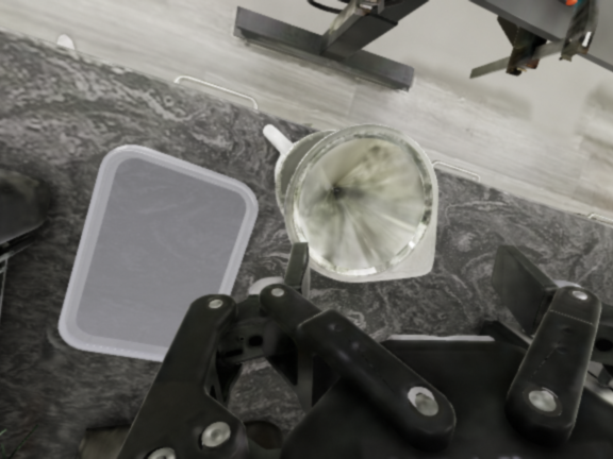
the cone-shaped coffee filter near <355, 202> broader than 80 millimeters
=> yes
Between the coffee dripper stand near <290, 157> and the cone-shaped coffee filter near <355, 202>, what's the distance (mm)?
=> 67 millimeters
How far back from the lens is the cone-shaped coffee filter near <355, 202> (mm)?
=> Close to 291 millimeters.
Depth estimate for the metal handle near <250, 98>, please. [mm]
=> Around 465 millimeters.
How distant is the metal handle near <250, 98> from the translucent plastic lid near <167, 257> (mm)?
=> 240 millimeters or so.
